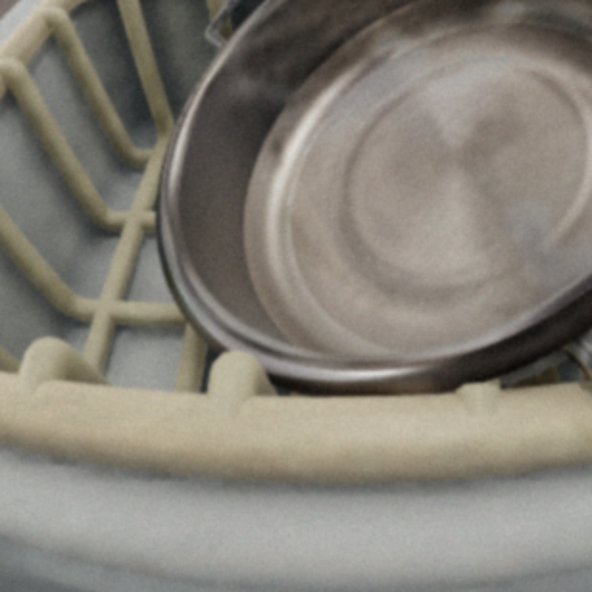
How far off is the yellow dish rack seen at <456, 425> from whoever took this picture?
=> The yellow dish rack seen at <456, 425> sits about 0.051 meters away.
Which sits further from the lens, the spot at pixel <385, 87> or the silver metal pot seen at <589, 81>?
=> That would be the spot at pixel <385, 87>.
How far is the spot at pixel <162, 45> from me, looking through this camera?
=> It's about 0.152 meters away.
Assess if the spot at pixel <360, 314> is at a larger distance from the camera than the spot at pixel <302, 66>.
=> No.
Distance of the yellow dish rack seen at <456, 425> relative to the silver metal pot seen at <589, 81>?
=> I'd say 0.074 meters.
depth from camera for the spot at pixel <62, 191>
=> Approximately 0.134 meters.
